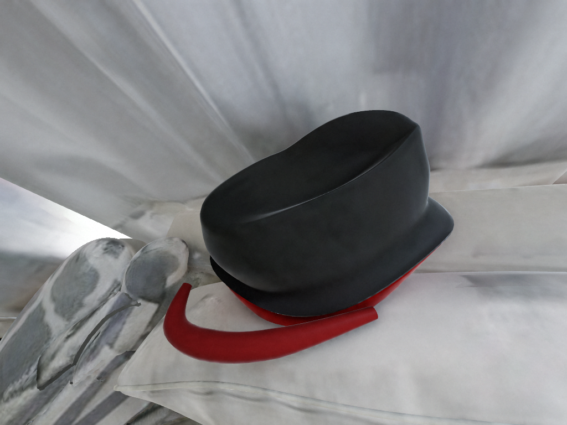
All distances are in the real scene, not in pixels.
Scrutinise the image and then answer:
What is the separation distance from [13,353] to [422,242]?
1.766 feet

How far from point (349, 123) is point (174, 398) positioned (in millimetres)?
313

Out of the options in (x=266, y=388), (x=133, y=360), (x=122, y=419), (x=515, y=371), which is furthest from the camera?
(x=122, y=419)

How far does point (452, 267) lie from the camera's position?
0.206 metres

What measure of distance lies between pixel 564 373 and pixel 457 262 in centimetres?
10.0

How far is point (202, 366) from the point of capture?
20.2cm

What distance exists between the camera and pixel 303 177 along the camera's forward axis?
0.159m

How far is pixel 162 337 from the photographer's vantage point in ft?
0.777

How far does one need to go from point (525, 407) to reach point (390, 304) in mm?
81

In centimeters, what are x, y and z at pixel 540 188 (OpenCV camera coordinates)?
(26.8, -2.5, 20.9)

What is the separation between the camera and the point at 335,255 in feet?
0.497

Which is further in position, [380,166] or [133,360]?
[133,360]

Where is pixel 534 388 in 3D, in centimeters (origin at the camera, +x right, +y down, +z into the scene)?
(14.6, 10.3, 11.7)

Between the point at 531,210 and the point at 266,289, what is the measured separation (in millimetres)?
275

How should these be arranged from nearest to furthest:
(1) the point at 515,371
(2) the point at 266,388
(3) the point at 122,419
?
(1) the point at 515,371 < (2) the point at 266,388 < (3) the point at 122,419

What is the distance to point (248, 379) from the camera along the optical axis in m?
0.182

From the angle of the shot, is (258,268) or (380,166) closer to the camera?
(380,166)

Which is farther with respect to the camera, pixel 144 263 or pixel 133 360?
pixel 144 263

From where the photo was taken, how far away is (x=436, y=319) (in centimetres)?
14.8

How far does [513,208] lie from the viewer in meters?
0.207

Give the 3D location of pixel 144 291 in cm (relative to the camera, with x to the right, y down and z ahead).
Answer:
(-20.5, 11.7, 29.6)

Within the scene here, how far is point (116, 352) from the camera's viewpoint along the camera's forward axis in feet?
0.860

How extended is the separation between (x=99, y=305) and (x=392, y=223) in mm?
421
